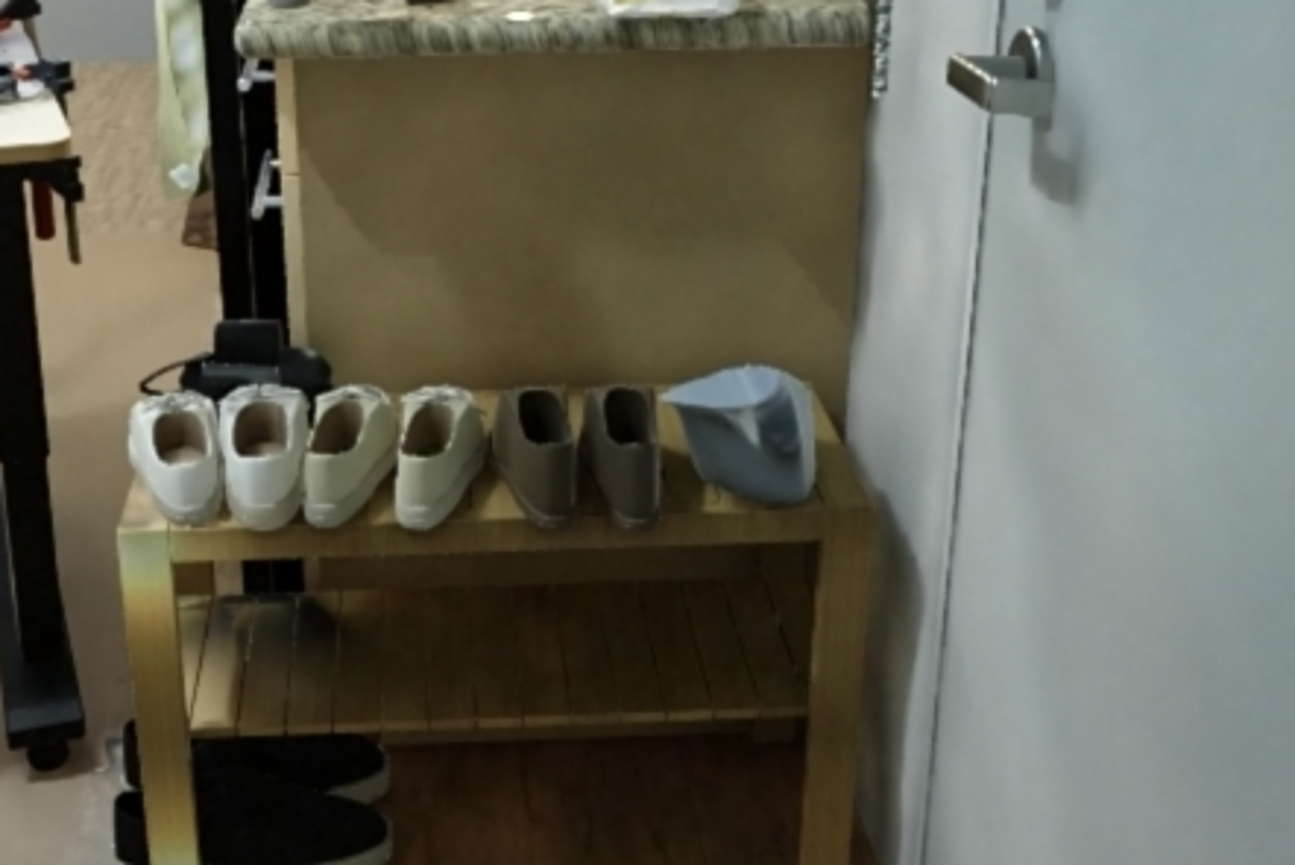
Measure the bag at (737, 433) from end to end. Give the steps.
Physical size ≈ 12.5 cm
Opposite edges: (682, 433), (814, 433)
Size in the image = 814 − 682 = 132 px
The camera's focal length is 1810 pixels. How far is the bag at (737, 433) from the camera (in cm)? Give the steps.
Depth = focal length × physical size ÷ size in the image = 1810 × 12.5 ÷ 132 = 171.4 cm
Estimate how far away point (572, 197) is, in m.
1.844
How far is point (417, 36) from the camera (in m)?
1.726
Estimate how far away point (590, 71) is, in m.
1.797
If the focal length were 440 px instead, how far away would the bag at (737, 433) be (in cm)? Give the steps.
Depth = focal length × physical size ÷ size in the image = 440 × 12.5 ÷ 132 = 41.7 cm
